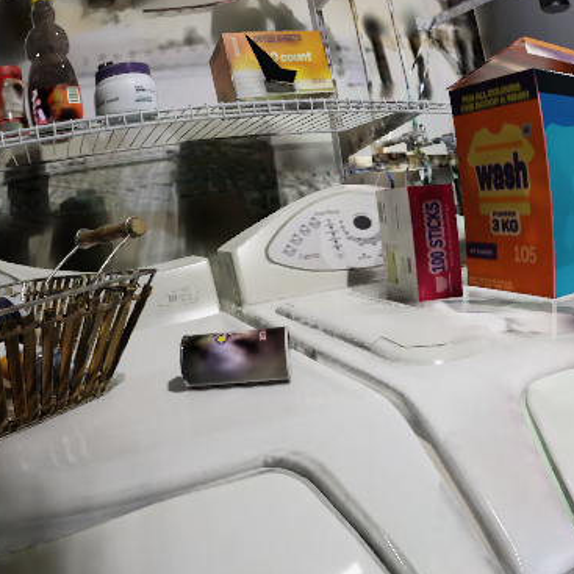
Question: Distance of the dark cylindrical container at pixel (216, 354) relative to the washing powder box at pixel (563, 135), in centimeters? Roughly is fine.
Answer: Around 49 centimetres.

Question: Along the viewing direction, how far away is pixel (399, 229), in centimeters? Roughly is fine.
Answer: Around 64 centimetres.

Question: Can you tell me whether the yellow capped bottle at pixel (55, 80) or the washing powder box at pixel (563, 135) is closer to the camera?
Answer: The washing powder box.

Question: How far into the scene is pixel (94, 462), counting from the camera, in centimeters? Roughly is fine.
Answer: Around 28 centimetres.

Question: Say the depth of the dark cylindrical container at pixel (216, 354). In centimeters, please. Roughly is fine.
Answer: Around 39 centimetres.

